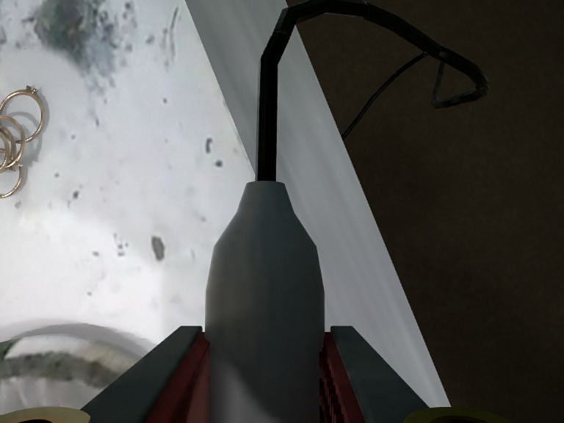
Q: The black cord within 20 centimetres of the fingers' ends? Answer yes or no.
A: Yes
